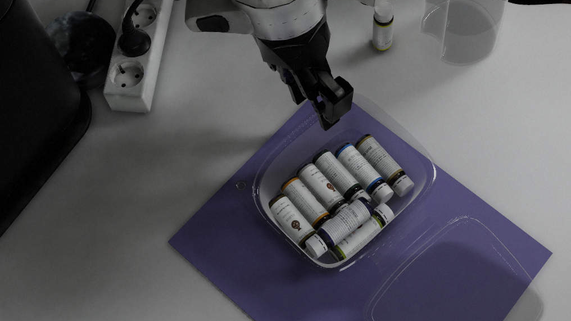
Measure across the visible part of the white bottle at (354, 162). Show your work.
True size ~ 6.4 cm
Edges: (339, 146), (376, 187)
Size in the image = sqrt((376 - 339)**2 + (187 - 146)**2) = 55 px
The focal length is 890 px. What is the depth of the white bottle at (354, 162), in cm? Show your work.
Depth = focal length * true size / size in the image = 890 * 6.4 / 55 = 103.6 cm
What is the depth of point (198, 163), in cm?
101.2
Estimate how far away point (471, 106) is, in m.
1.048
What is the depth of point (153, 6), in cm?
106.6
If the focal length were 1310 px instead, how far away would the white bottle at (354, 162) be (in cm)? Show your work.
Depth = focal length * true size / size in the image = 1310 * 6.4 / 55 = 152.4 cm
